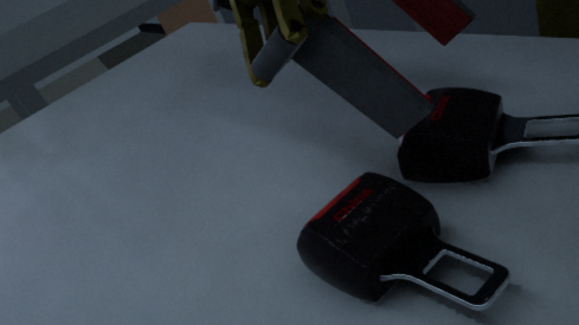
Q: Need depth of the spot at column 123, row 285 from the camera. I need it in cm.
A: Along the camera's viewing axis, the spot at column 123, row 285 is 29.6 cm out.
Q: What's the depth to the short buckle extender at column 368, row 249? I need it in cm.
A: Measured from the camera, the short buckle extender at column 368, row 249 is 21.0 cm away.
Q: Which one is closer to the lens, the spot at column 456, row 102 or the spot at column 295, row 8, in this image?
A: Comparing how far the spot at column 456, row 102 and the spot at column 295, row 8 are from the camera, the nearer is the spot at column 295, row 8.
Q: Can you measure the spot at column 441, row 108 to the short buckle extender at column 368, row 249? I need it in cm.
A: distance from the spot at column 441, row 108 to the short buckle extender at column 368, row 249 is roughly 9.5 cm
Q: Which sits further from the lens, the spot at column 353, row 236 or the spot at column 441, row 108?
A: Between the spot at column 441, row 108 and the spot at column 353, row 236, the object deeper in the scene is the spot at column 441, row 108.
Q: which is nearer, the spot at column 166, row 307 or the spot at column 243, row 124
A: Between the spot at column 166, row 307 and the spot at column 243, row 124, the one closer to the camera is the spot at column 166, row 307.
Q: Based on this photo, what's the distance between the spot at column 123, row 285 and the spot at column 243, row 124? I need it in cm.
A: From the spot at column 123, row 285 to the spot at column 243, row 124 it is 16.3 cm.
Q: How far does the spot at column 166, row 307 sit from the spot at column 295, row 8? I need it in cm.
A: The 3D distance between the spot at column 295, row 8 and the spot at column 166, row 307 comes to 16.2 cm.
